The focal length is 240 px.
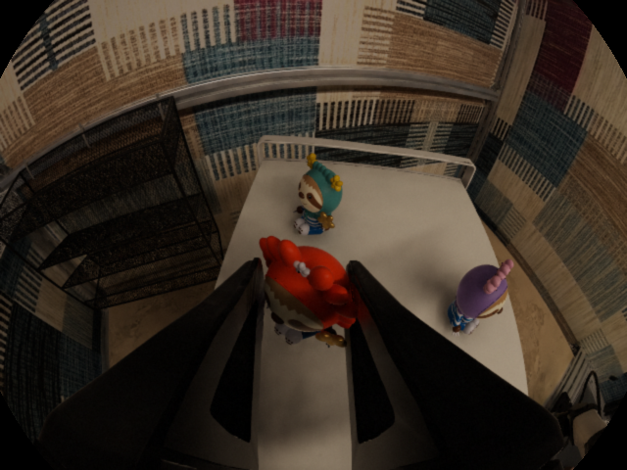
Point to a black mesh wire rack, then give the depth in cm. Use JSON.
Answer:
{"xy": [70, 240], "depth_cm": 28.0}

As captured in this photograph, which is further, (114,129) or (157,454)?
(114,129)

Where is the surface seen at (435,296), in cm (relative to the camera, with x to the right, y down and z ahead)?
(7.4, 3.7, 13.1)

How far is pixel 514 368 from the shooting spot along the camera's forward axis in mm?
95

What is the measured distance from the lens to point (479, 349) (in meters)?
0.11

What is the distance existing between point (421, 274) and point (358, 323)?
86 millimetres

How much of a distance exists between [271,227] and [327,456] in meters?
0.14

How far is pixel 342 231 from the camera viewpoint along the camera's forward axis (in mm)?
162

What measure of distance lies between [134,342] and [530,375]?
2.993 ft

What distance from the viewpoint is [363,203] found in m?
0.18

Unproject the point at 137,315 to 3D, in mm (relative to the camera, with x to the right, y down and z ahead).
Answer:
(-402, 185, 428)

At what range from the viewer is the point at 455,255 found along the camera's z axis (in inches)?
5.92

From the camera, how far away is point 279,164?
0.21m

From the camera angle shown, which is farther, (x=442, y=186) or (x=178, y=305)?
(x=178, y=305)

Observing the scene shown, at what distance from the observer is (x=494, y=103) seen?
1.597 feet

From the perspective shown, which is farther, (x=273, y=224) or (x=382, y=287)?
(x=273, y=224)

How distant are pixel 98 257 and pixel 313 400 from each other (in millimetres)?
503

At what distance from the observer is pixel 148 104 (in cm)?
23.5
